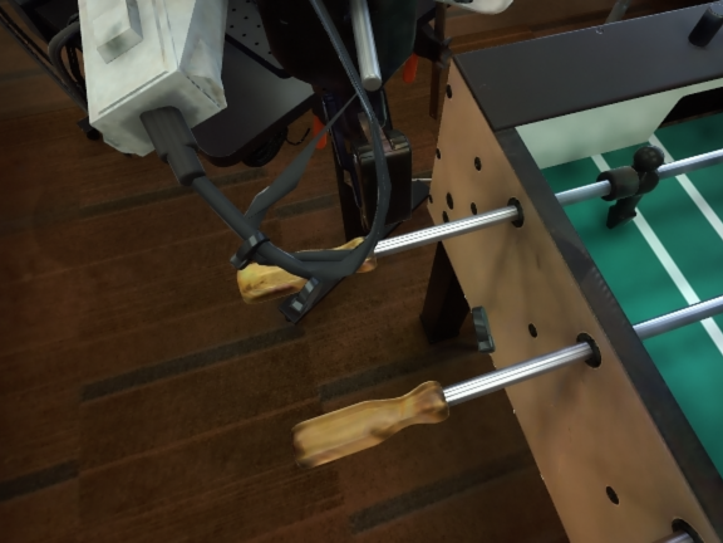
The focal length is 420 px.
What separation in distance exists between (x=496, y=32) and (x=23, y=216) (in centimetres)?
186.4

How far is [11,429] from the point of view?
3.773ft

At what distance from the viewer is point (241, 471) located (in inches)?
42.25

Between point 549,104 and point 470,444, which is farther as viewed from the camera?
point 470,444

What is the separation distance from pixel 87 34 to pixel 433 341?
3.548 feet

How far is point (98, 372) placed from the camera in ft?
3.943

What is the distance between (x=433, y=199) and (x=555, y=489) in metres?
0.443

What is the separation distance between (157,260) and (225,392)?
474 mm

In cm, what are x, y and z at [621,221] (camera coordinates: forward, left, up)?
(46.5, -30.0, 5.7)

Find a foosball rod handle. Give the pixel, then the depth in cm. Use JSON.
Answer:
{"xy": [359, 421], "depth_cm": 32.4}

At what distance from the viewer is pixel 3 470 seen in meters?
1.108

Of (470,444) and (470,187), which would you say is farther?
(470,444)

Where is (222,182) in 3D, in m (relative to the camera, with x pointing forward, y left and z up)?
(1.463, 0.457, 0.295)

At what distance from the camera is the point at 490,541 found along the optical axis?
0.974m

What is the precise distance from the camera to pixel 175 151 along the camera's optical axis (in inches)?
5.51

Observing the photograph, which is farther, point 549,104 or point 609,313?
point 549,104

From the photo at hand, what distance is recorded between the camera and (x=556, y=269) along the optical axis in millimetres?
372

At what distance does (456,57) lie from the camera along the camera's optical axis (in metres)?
0.467
